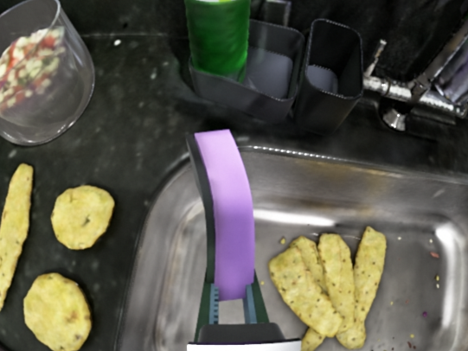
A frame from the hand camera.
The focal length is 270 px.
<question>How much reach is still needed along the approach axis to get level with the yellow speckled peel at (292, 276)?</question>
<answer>0.178 m.</answer>
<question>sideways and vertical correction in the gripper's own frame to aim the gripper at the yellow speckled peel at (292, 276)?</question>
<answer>0.099 m right; 0.138 m down.</answer>
